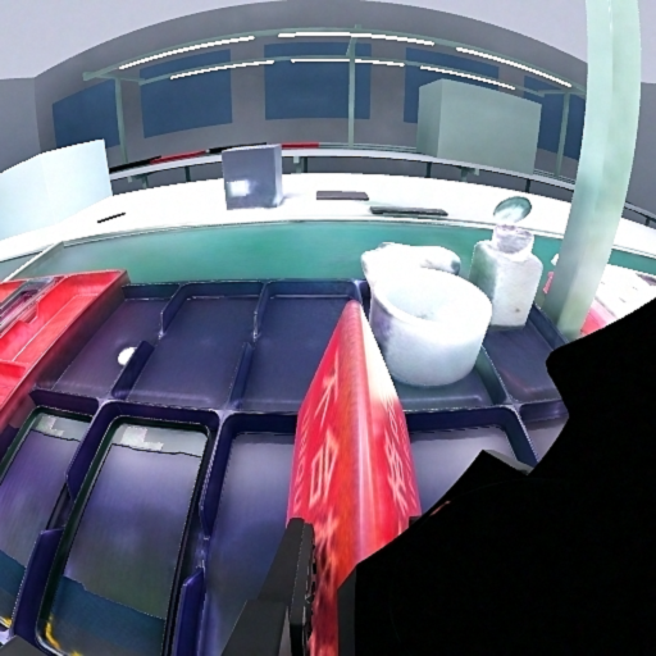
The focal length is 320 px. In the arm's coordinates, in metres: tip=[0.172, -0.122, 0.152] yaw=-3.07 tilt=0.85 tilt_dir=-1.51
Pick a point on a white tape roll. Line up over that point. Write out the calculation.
White tape roll: at (431, 336)
Going straight down, the gripper lands at: (346, 587)
Error right in the image ≈ 0.059 m
Error up in the image ≈ 0.136 m
Image right, in the arm's axes = (cos(yaw), sin(yaw)) = (cos(-3.07), sin(-3.07)) = (-0.997, -0.072)
Image up, in the arm's axes = (-sin(yaw), cos(yaw)) = (0.072, -0.997)
Move = error right * image right + error up * image up = 0.059 * (-0.997, -0.072) + 0.136 * (0.072, -0.997) = (-0.049, -0.140) m
Target = tip + move = (0.172, -0.122) + (-0.049, -0.140) = (0.123, -0.262) m
Length of the move = sqrt((-0.049)^2 + (-0.140)^2) = 0.148 m
Lined up already (within 0.02 m)? 0.148 >= 0.02, so no
